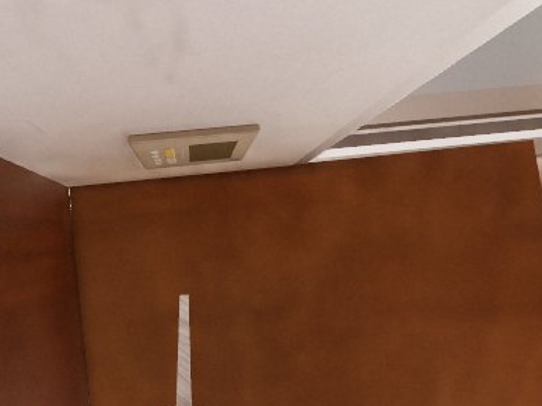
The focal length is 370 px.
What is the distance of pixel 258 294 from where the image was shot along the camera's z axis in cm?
57.5

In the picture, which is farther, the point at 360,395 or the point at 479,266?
the point at 479,266

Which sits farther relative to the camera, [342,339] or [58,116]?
[342,339]

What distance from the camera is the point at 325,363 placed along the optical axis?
58.0cm

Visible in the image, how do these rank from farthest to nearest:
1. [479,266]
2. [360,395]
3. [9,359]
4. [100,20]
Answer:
[479,266] → [360,395] → [9,359] → [100,20]

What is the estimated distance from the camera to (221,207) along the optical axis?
0.586 meters

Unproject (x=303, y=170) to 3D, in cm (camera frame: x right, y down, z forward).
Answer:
(4.6, -4.9, 62.4)

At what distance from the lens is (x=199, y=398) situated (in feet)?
1.741

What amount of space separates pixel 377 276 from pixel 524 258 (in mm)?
247

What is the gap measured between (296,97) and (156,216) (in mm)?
335

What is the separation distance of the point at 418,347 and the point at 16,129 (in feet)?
2.048

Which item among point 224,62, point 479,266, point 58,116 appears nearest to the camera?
point 224,62

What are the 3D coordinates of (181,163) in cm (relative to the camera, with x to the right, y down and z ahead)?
(-11.2, -4.7, 44.6)

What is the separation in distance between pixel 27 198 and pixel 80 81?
0.243 meters

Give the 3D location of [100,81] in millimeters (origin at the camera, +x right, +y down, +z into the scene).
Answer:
(-108, -75, 226)

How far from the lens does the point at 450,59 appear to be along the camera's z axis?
29.2cm

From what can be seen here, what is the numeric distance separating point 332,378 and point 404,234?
259mm

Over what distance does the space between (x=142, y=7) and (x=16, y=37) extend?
6.3cm

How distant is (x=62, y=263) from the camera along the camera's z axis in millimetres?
468

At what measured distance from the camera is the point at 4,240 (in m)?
0.323

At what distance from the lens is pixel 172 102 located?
0.280m

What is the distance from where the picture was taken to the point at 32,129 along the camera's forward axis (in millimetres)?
283

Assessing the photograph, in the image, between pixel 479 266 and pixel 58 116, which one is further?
pixel 479 266
